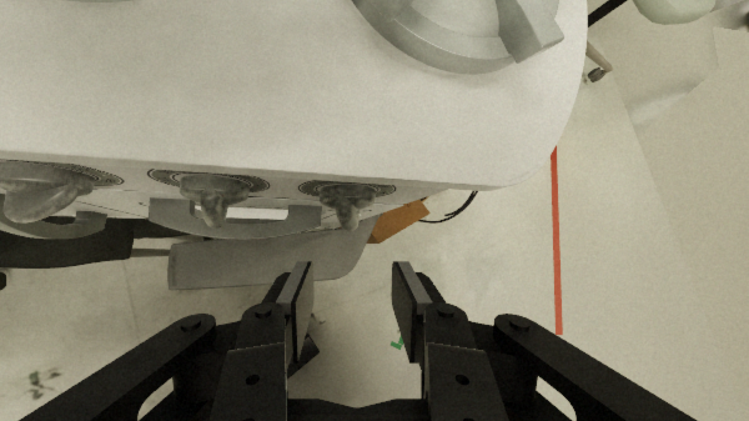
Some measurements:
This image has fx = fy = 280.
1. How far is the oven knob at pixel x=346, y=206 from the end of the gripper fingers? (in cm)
About 4.7 cm from the oven knob at pixel x=346, y=206.
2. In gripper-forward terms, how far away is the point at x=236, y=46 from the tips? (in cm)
1.3 cm from the fingertips.
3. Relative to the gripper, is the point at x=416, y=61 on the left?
Nope.
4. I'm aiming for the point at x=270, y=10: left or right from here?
The answer is left.
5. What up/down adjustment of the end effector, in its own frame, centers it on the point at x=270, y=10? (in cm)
The gripper's vertical error to the point at x=270, y=10, expressed in its own frame, is 12.0 cm up.
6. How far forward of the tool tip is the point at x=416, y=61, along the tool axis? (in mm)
About 35 mm along the axis.
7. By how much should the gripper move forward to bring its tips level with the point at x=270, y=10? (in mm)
Approximately 23 mm.
